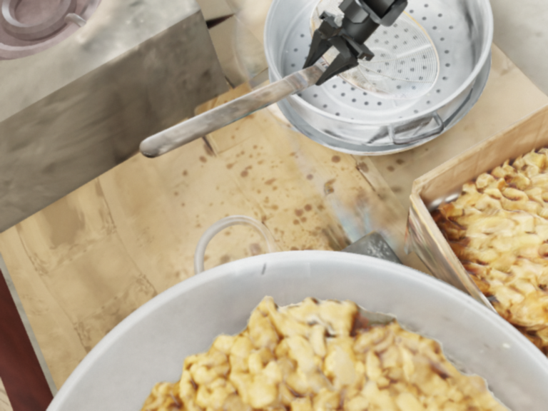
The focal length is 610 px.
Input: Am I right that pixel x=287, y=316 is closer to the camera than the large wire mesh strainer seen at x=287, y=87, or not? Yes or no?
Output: yes
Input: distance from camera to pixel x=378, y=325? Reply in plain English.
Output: The camera is 0.688 m from pixel x=378, y=325.
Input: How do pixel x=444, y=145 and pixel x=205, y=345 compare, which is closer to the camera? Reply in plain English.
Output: Pixel x=205, y=345, I think.
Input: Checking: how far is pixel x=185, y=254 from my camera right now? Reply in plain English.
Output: The depth is 1.240 m.
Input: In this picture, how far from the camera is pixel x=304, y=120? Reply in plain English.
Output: Pixel x=304, y=120 sits about 1.237 m away.
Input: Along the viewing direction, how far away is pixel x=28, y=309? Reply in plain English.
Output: It's roughly 1.242 m from the lens.
